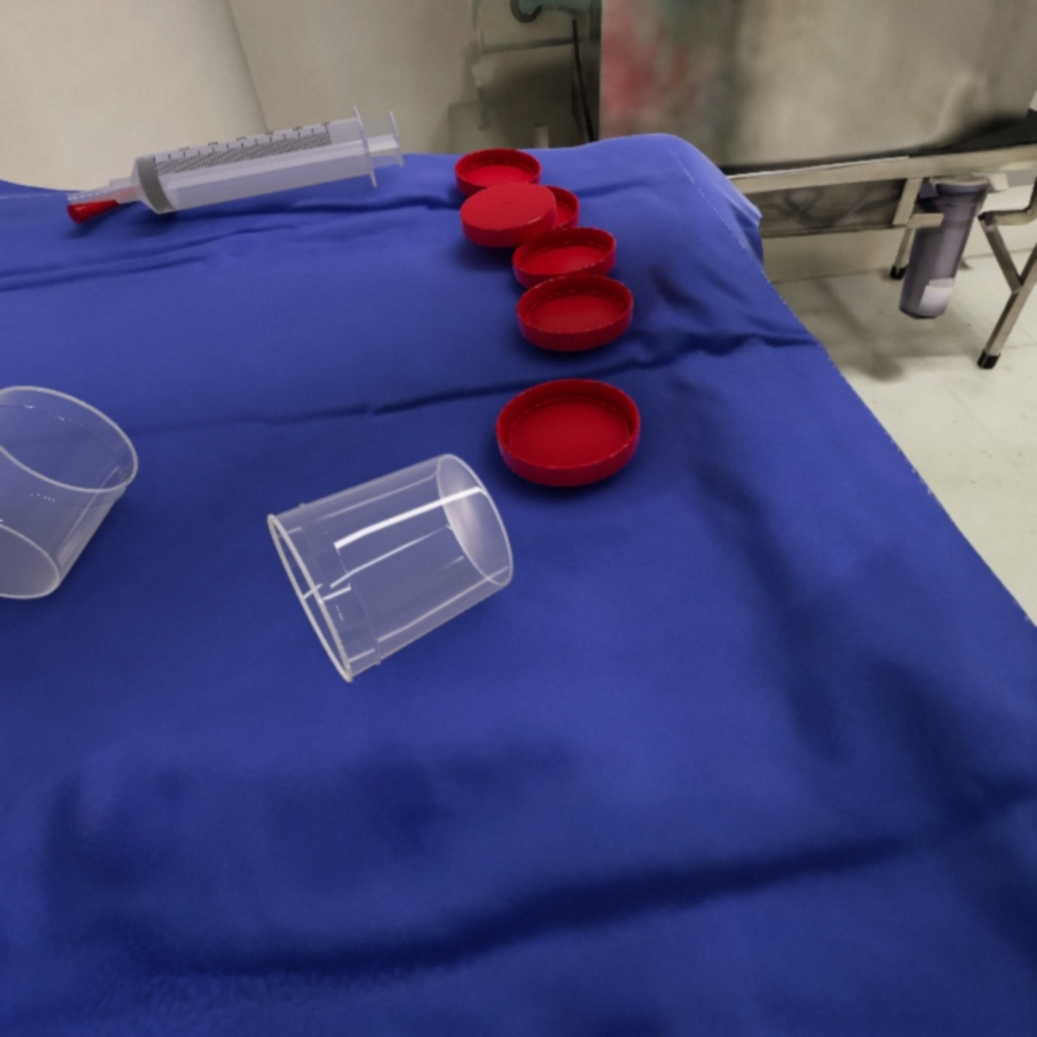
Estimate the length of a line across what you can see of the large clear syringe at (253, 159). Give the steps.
Physical size ≈ 15.5 cm
Edges: (131, 175), (399, 142)
Size in pixels = √((399 - 131)² + (175 - 142)²) = 270 px
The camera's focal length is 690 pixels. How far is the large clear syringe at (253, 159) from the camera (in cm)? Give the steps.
Depth = focal length · physical size / size in pixels = 690 · 15.5 / 270 = 39.6 cm
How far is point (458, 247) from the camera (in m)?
0.393
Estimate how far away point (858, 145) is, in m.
1.261
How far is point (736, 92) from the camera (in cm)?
118.4
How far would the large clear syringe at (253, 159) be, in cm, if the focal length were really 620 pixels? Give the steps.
Depth = focal length · physical size / size in pixels = 620 · 15.5 / 270 = 35.6 cm
